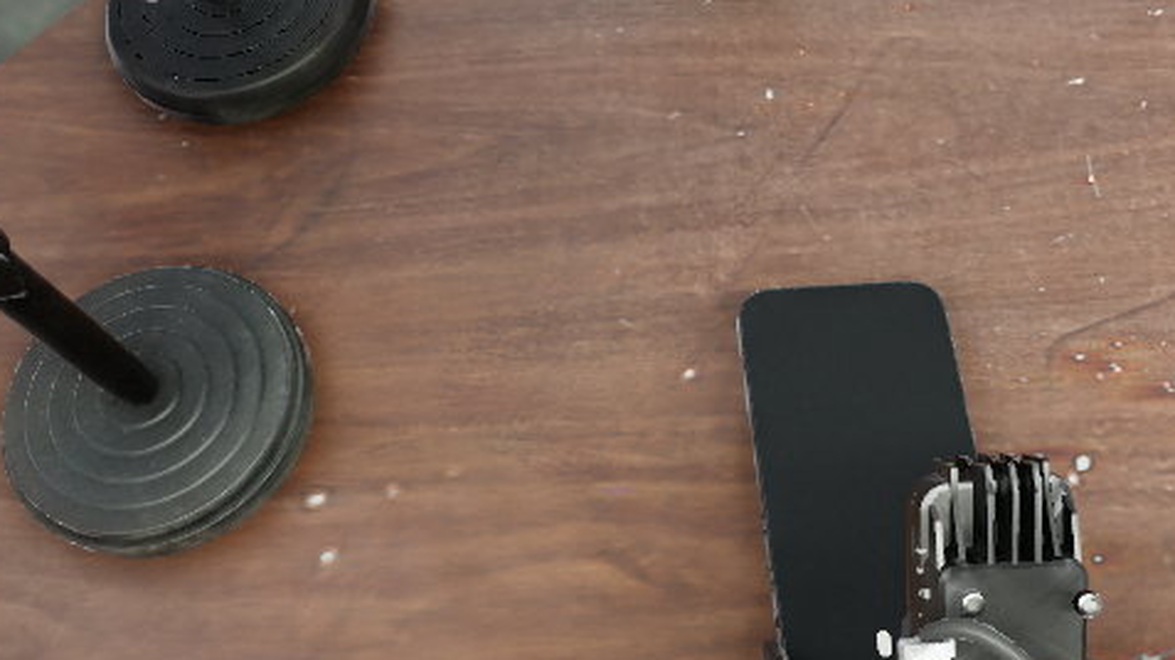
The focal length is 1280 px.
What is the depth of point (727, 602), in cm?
43.6
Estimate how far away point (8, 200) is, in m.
0.524
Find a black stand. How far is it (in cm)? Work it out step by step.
Location: (99, 464)
Opposite edges: (57, 536), (136, 270)
Apparent span = sqrt((136 - 57)^2 + (536 - 270)^2) = 277 px
Real span: about 10.3 cm
Depth = focal length * real span / apparent span = 1280 * 10.3 / 277 = 47.6 cm
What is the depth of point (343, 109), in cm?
53.0
